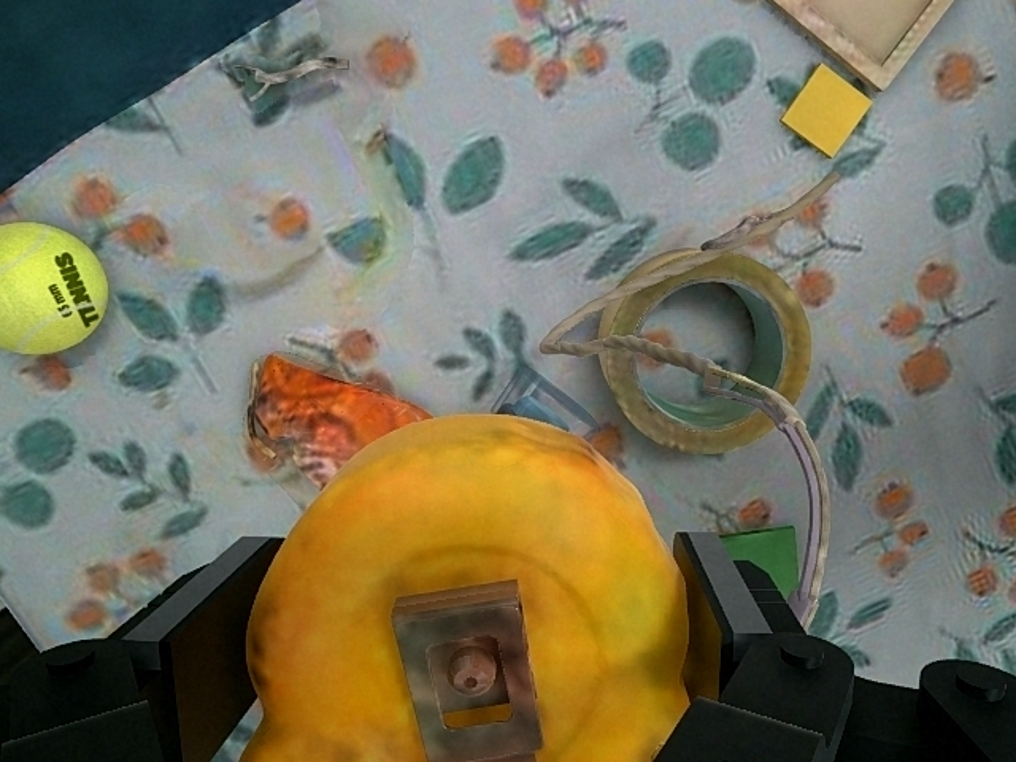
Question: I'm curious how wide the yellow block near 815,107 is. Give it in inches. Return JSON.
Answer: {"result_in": 1.4}

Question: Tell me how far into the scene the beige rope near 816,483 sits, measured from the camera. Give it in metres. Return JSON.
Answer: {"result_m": 0.155}

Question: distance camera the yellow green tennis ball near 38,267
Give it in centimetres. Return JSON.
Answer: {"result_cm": 37.6}

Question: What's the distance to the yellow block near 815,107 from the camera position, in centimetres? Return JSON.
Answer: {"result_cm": 41.7}

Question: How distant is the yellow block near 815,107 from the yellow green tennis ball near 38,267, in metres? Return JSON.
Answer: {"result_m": 0.399}

